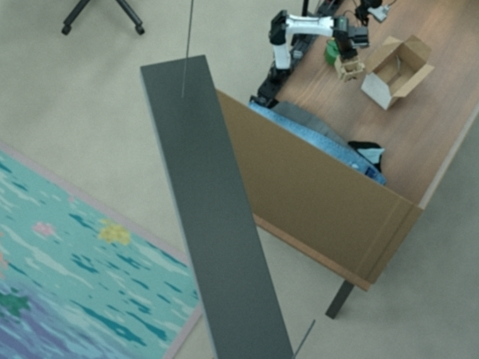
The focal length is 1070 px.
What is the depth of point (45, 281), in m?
4.803
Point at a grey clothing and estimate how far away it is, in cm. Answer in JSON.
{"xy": [291, 109], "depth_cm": 447.6}
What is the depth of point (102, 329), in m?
4.744
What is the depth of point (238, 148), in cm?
386.9
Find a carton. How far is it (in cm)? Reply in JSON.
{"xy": [417, 60], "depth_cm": 458.5}
